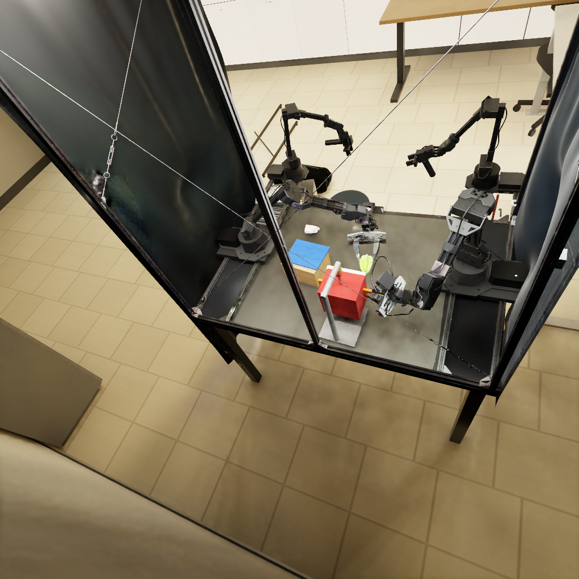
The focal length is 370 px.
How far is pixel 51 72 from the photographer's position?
3.156 feet

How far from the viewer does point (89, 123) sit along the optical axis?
1.07 meters

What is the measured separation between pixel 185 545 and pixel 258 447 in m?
0.81

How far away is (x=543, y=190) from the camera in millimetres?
1187

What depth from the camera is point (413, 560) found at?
5.198 ft

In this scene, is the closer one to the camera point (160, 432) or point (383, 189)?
point (160, 432)

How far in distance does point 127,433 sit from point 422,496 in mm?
1690

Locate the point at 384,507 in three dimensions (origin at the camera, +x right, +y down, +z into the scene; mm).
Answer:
(441, 1015, 1719)

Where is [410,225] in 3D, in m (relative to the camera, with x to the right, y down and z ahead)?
(0.546, -0.288, 1.669)

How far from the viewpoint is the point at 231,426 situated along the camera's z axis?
211.8 centimetres

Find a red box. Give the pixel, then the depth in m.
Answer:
(332, 293), 1.308 m

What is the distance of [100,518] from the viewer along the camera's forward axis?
109.0 centimetres

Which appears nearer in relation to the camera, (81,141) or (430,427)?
(81,141)

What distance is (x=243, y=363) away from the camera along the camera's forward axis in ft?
6.59

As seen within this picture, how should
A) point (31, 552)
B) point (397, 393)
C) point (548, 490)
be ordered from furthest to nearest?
point (397, 393) → point (548, 490) → point (31, 552)

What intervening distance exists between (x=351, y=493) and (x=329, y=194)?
2184 millimetres

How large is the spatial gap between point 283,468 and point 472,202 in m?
1.57

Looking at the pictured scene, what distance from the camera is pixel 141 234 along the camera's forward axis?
1.32m
